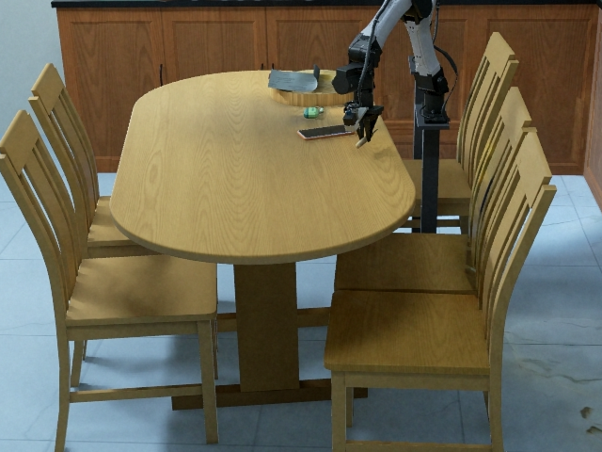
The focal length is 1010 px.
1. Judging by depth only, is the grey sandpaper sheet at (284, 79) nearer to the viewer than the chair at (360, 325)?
No.
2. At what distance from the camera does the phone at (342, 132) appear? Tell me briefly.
I'd estimate 3.04 m.
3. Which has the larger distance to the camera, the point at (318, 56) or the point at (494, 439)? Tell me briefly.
The point at (318, 56), I'd say.
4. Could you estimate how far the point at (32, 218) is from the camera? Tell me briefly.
Estimated at 2.60 m.
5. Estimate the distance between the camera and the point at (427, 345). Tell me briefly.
The camera is 2.55 m from the point at (427, 345).
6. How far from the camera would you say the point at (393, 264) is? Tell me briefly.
Around 2.98 m.
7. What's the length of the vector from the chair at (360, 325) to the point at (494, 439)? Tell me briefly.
Looks like 0.45 m.
